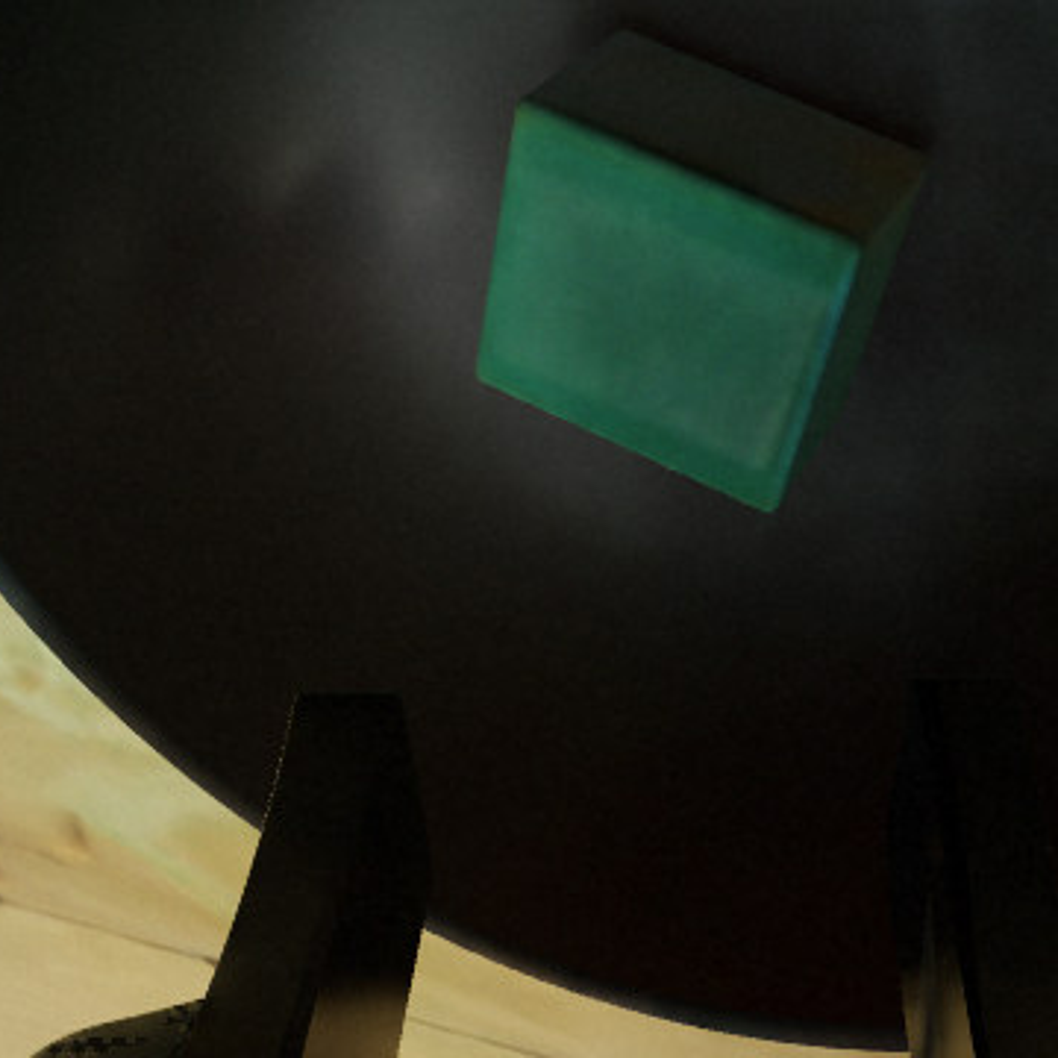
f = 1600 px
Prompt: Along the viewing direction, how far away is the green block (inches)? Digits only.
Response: 6.6

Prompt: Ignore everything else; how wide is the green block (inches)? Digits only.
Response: 1.7

